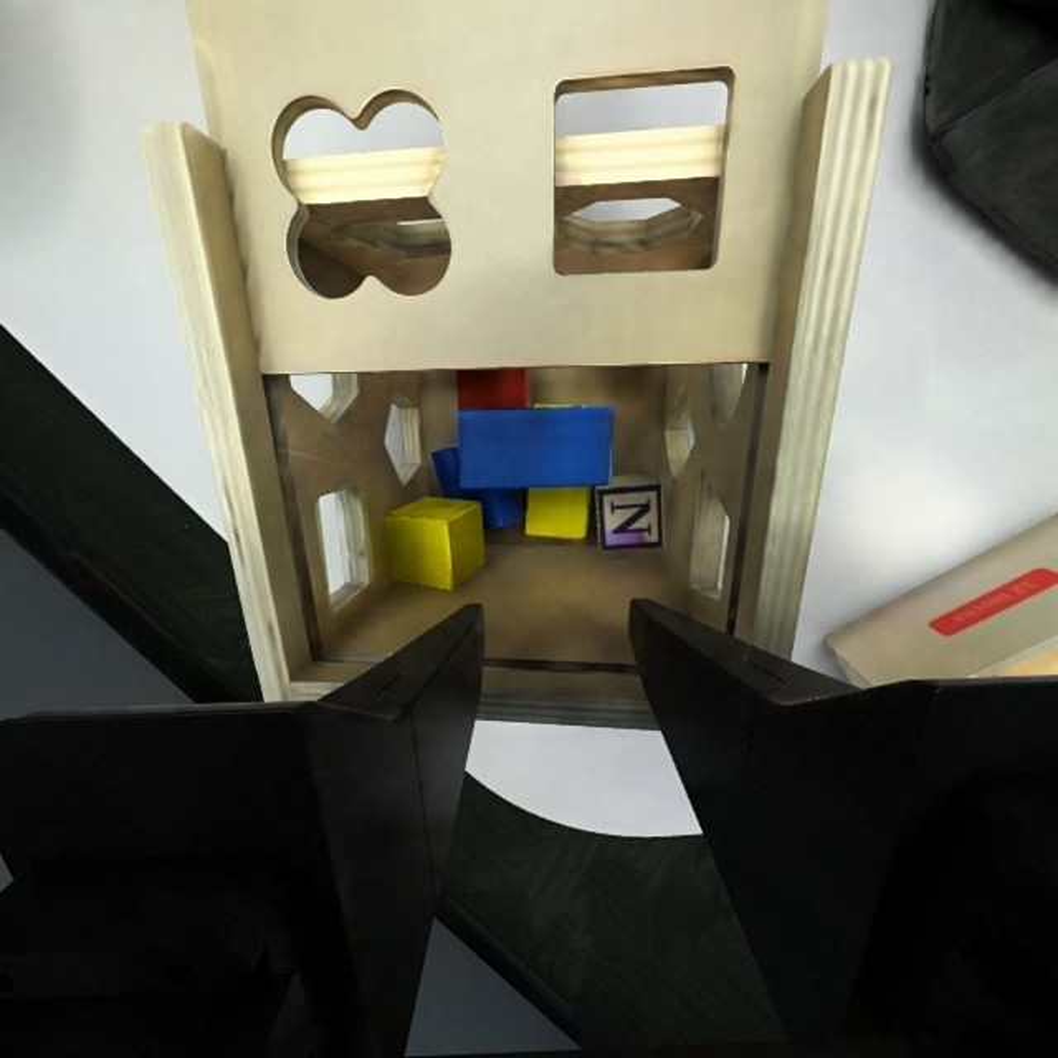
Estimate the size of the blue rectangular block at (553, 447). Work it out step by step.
Physical span ~ 5.8 cm
Edges: (458, 449), (613, 446)
Span in the image = sqrt((613 - 458)**2 + (449 - 446)**2) = 155 px
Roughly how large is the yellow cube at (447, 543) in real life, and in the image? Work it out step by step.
Physical span ~ 4.0 cm
Edges: (388, 543), (484, 543)
Span in the image = 484 - 388 = 96 px
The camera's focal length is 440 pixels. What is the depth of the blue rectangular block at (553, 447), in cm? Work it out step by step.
Depth = focal length * physical span / span in the image = 440 * 5.8 / 155 = 16.5 cm
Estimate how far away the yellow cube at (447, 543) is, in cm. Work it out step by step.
Depth = focal length * physical span / span in the image = 440 * 4.0 / 96 = 18.3 cm
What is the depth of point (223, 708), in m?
0.035
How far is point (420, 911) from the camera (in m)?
0.062
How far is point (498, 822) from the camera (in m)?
1.307
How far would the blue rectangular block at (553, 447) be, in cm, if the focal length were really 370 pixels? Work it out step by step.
Depth = focal length * physical span / span in the image = 370 * 5.8 / 155 = 13.8 cm
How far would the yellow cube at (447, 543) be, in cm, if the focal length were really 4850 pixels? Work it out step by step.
Depth = focal length * physical span / span in the image = 4850 * 4.0 / 96 = 202.1 cm
